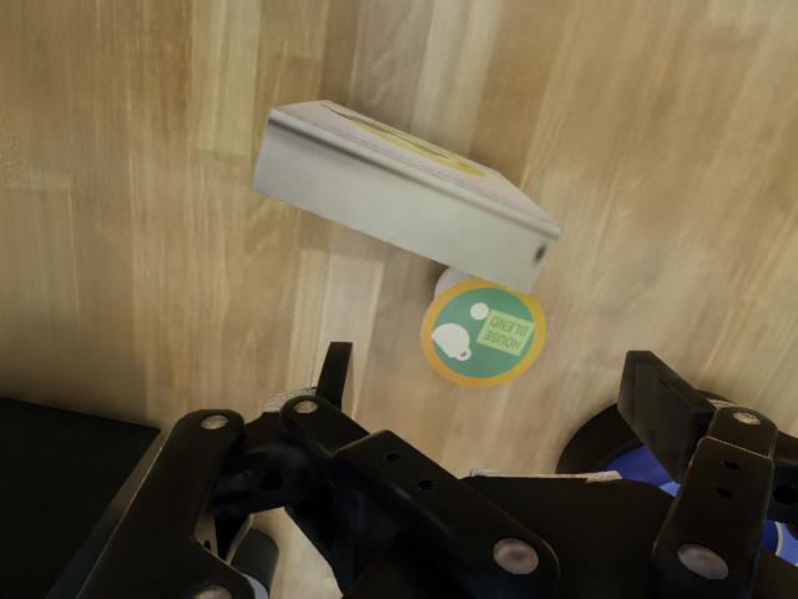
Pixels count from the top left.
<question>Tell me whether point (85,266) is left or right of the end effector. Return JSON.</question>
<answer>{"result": "left"}</answer>
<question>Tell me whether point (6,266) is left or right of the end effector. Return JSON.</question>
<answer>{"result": "left"}</answer>
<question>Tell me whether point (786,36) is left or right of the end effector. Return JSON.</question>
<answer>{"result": "right"}</answer>
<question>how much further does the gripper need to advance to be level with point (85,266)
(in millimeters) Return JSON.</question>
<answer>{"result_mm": 80}</answer>
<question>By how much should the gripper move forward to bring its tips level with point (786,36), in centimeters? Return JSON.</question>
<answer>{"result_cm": 6.9}</answer>
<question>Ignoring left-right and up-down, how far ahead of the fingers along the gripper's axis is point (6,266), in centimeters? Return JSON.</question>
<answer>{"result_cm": 8.1}</answer>
